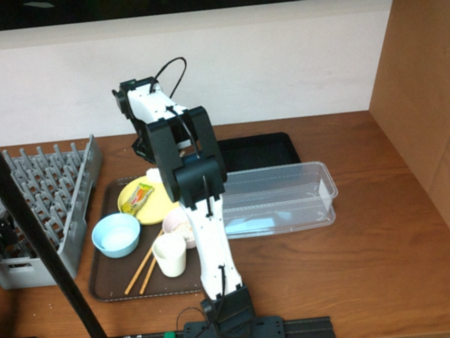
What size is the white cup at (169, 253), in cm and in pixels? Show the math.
Physical size ≈ 10.1 cm
Opposite edges: (169, 233), (169, 276)
Size in the image = 276 - 233 = 43 px
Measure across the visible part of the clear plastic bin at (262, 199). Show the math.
Physical size ≈ 29.7 cm
Opposite edges: (226, 203), (336, 188)
Size in the image = sqrt((336 - 226)^2 + (203 - 188)^2) = 111 px
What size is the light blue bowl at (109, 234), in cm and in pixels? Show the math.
Physical size ≈ 12.0 cm
Opposite edges: (101, 251), (134, 217)
Size in the image = sqrt((134 - 101)^2 + (251 - 217)^2) = 47 px
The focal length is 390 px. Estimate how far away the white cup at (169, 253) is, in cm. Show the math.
Depth = focal length * physical size / size in the image = 390 * 10.1 / 43 = 91.6 cm
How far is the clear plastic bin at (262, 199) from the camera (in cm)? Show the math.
Depth = focal length * physical size / size in the image = 390 * 29.7 / 111 = 104.4 cm
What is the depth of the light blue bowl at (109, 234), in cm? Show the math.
Depth = focal length * physical size / size in the image = 390 * 12.0 / 47 = 99.6 cm
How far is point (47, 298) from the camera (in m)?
0.914
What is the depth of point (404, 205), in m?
1.037
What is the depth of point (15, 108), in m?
1.285
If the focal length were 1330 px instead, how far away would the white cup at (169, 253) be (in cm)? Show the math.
Depth = focal length * physical size / size in the image = 1330 * 10.1 / 43 = 312.4 cm
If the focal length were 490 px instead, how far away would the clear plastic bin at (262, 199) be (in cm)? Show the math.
Depth = focal length * physical size / size in the image = 490 * 29.7 / 111 = 131.1 cm
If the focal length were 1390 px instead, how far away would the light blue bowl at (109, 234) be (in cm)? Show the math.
Depth = focal length * physical size / size in the image = 1390 * 12.0 / 47 = 354.9 cm
